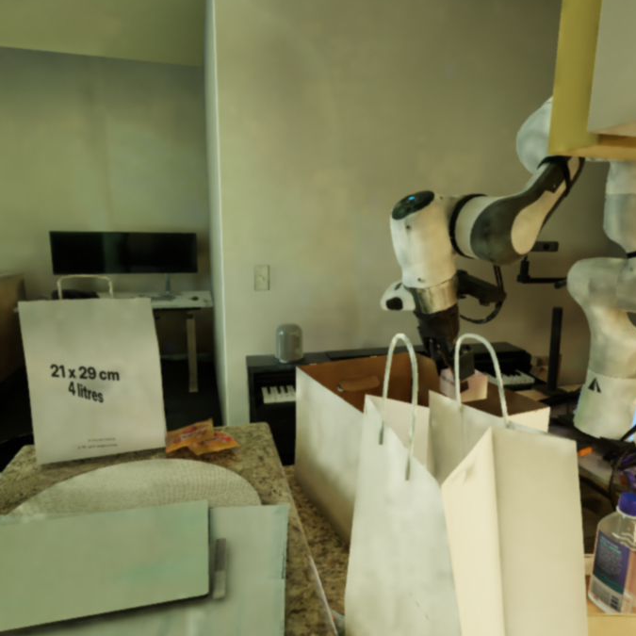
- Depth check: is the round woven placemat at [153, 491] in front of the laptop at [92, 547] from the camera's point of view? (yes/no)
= no
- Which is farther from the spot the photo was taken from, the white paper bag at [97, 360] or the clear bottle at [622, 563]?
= white paper bag
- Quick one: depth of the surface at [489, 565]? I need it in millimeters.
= 352
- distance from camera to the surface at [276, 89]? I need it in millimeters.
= 2092
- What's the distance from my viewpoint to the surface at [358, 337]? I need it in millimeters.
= 2422
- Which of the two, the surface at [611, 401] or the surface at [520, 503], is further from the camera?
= surface at [611, 401]
